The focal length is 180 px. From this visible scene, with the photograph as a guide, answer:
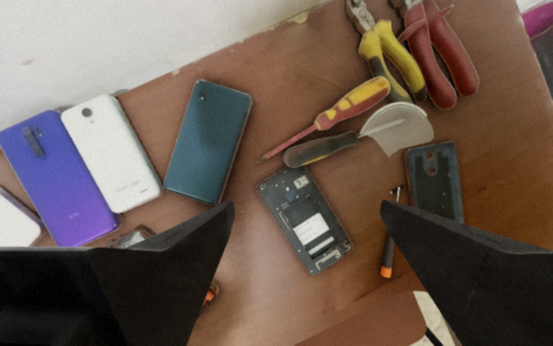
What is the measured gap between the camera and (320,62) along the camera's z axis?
0.235 meters

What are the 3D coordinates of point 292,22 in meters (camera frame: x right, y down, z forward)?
(0.020, -0.192, 0.231)

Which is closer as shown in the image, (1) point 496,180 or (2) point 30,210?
(2) point 30,210

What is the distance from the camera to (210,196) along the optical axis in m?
0.223

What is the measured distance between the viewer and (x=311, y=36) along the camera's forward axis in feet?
0.763

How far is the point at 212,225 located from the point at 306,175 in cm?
16.5

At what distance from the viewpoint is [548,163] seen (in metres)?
0.257

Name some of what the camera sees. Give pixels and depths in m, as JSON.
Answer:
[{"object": "small black screwdriver", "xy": [389, 247], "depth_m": 0.241}, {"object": "yellow cutting pliers", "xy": [379, 35], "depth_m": 0.225}, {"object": "blue purple phone", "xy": [42, 162], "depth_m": 0.211}, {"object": "red pliers", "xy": [418, 27], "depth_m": 0.216}, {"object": "white phone", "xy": [111, 161], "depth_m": 0.214}, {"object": "teal phone", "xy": [215, 148], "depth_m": 0.221}]

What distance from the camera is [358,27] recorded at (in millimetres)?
224

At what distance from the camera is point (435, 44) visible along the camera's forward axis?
0.763 ft

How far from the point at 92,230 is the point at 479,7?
0.574 m

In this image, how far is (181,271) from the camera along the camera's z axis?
0.202 feet

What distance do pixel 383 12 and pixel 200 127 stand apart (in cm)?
28.0

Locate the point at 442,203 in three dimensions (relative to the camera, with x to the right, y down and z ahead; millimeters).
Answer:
(230, 42, 249)

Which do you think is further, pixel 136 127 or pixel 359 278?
pixel 359 278

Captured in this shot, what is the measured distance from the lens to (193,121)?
8.59 inches

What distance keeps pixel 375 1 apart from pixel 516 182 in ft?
1.047
